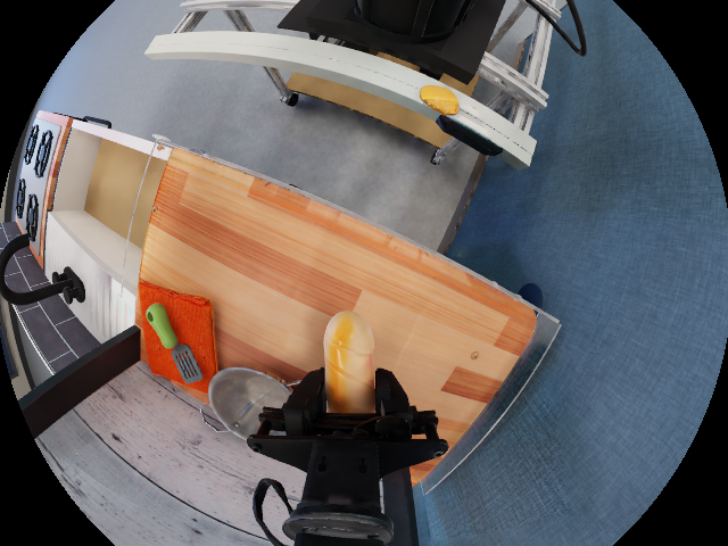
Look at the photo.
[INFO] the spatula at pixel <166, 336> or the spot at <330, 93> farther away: The spot at <330, 93>.
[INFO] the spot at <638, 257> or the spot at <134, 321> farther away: The spot at <134, 321>.
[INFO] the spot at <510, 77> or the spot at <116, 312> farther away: The spot at <116, 312>.
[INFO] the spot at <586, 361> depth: 17 cm.
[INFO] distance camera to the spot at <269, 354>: 21 cm.
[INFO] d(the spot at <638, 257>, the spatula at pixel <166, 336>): 46 cm.
